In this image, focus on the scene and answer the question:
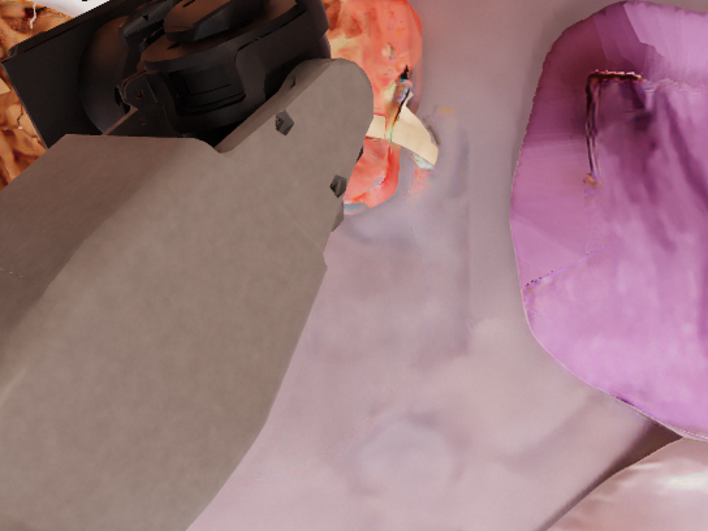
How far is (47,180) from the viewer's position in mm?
315

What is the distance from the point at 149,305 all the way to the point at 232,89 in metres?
0.082

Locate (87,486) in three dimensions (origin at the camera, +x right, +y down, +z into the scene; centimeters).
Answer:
(-7.6, 6.3, 26.9)

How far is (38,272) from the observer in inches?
10.53

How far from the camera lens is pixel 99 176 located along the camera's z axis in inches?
11.64

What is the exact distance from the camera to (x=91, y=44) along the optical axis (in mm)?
426

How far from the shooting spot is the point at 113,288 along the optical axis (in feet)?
0.875

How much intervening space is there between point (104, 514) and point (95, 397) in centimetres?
3.6

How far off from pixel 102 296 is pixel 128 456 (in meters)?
0.048

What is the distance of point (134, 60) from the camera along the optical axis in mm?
378

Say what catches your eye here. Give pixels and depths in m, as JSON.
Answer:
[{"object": "purple bag", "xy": [694, 198], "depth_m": 1.028}]

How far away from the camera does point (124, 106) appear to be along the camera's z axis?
0.380m

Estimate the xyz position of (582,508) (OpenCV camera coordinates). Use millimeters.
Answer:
(283, 302, 1195)

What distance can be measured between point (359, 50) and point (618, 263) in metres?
0.362

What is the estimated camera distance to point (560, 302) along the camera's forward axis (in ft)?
3.604
